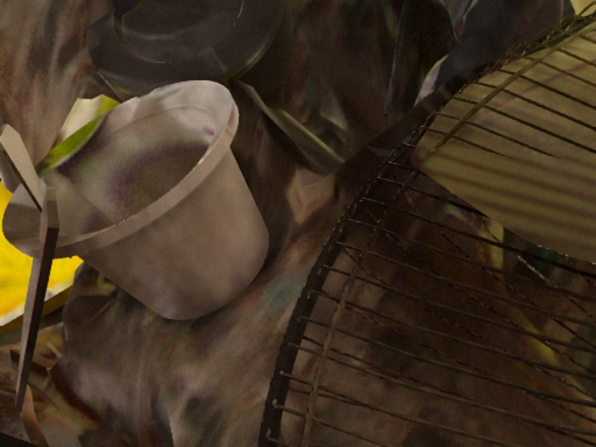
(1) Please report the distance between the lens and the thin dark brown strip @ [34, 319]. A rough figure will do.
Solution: 0.20 meters
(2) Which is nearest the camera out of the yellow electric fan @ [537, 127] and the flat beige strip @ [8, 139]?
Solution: The yellow electric fan
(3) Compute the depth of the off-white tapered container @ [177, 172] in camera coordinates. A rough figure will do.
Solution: 0.31 meters
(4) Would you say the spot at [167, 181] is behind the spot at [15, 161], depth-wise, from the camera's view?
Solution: Yes
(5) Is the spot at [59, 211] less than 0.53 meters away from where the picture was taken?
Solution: Yes
